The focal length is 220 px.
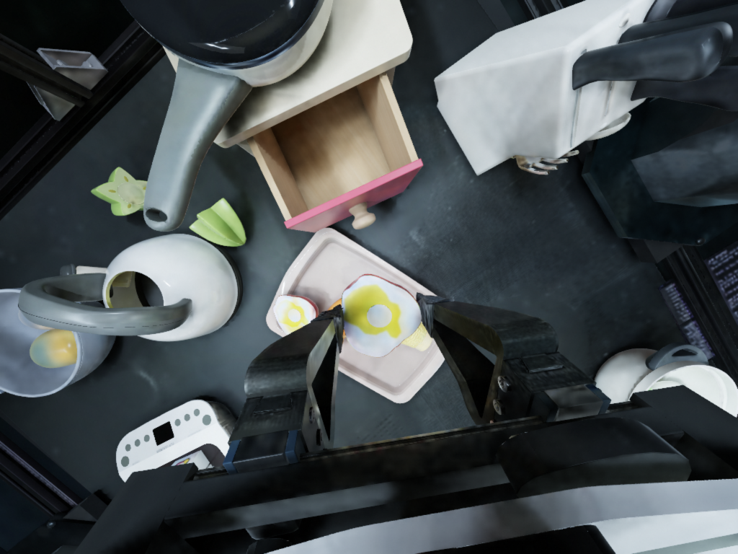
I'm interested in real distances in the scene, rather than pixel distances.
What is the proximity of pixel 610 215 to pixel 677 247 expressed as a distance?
87 millimetres

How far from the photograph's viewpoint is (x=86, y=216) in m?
0.262

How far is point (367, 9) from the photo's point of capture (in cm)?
13.9

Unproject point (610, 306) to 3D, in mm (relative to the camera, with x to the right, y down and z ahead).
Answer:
(313, 38, 284)

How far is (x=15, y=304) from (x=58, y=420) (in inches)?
6.92

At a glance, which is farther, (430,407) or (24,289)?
(430,407)

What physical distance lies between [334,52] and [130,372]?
1.412 ft

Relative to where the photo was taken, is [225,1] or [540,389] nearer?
[540,389]

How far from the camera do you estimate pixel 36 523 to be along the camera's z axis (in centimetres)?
33.0

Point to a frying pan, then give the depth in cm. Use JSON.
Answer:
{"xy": [175, 174], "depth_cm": 11.7}

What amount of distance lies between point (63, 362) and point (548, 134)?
51.8cm

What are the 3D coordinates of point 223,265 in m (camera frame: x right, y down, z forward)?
(-0.167, -0.014, 0.250)

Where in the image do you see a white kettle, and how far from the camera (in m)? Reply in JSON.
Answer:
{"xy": [166, 288], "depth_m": 0.207}

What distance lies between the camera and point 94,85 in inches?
8.75

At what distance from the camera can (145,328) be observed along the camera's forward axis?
0.584ft

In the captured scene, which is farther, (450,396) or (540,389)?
(450,396)

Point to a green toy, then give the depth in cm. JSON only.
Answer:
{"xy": [221, 227], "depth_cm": 23.2}

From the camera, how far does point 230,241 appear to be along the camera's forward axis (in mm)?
251

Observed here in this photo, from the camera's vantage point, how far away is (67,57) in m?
0.207

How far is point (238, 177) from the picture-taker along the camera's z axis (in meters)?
0.256

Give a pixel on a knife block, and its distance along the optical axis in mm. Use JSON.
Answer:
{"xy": [656, 57], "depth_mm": 97}
